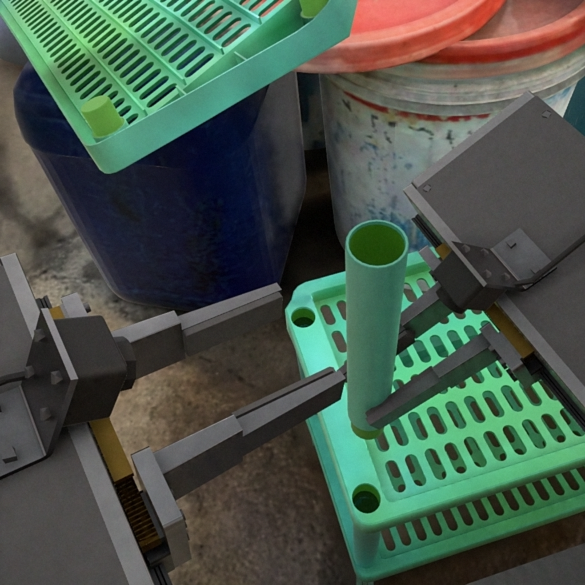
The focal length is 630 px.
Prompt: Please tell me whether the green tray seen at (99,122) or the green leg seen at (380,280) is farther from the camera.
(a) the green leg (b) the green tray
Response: b

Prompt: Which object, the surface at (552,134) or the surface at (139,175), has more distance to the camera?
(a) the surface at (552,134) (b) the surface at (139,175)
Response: b

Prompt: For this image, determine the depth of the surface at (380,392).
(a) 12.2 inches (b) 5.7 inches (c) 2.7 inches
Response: a

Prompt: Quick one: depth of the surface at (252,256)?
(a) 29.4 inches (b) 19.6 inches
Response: a

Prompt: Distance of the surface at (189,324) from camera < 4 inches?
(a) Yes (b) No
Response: b

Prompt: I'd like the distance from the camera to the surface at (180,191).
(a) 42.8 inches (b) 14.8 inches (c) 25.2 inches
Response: c

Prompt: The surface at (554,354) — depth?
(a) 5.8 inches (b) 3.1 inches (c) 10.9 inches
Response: c

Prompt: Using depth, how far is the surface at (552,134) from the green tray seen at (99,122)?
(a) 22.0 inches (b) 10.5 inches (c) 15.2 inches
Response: b

